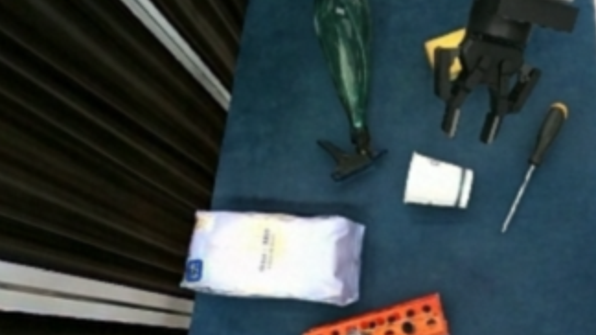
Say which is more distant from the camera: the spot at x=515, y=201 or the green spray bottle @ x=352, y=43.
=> green spray bottle @ x=352, y=43
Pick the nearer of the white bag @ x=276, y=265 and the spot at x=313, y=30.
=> white bag @ x=276, y=265
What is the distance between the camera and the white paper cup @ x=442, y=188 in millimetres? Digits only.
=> 626
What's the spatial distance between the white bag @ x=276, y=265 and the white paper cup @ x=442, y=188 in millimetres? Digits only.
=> 247
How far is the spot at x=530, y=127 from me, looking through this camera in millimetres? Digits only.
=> 673
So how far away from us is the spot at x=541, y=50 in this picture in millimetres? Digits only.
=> 714
